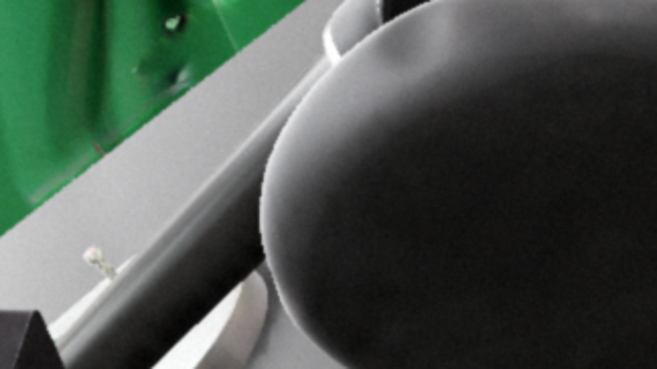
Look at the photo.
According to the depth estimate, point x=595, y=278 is 13.7 cm from the camera.
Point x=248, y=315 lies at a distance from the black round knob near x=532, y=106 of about 47.6 cm.
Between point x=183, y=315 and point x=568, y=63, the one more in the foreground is point x=568, y=63.
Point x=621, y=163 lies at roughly 12.3 cm from the camera.
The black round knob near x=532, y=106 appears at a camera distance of 11.8 cm.
